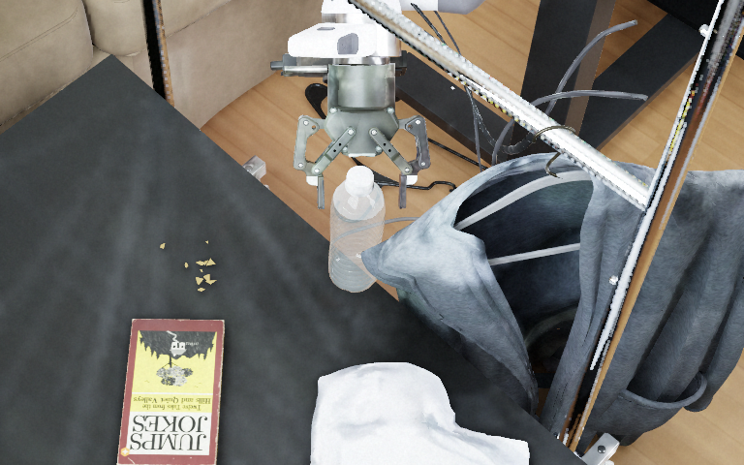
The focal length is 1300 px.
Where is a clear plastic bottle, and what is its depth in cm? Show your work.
Pixel: (362, 221)
Edge pixels: (330, 235), (382, 237)
Size in pixels = √((382 - 330)² + (237 - 235)²) = 52 px
Real size ≈ 5.9 cm
Depth = focal length × real size / size in pixels = 1300 × 5.9 / 52 = 147.5 cm
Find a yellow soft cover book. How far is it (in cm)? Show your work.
Pixel: (182, 354)
Edge pixels: (124, 389), (220, 395)
Size in pixels = √((220 - 124)² + (395 - 389)²) = 96 px
Real size ≈ 10.7 cm
Depth = focal length × real size / size in pixels = 1300 × 10.7 / 96 = 144.9 cm
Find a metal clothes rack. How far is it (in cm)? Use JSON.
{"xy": [649, 236], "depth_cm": 116.7}
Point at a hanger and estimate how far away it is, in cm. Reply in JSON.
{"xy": [547, 179], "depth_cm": 125.7}
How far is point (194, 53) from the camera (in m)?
2.117
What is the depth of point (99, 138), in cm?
167.9
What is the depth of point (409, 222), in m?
2.178
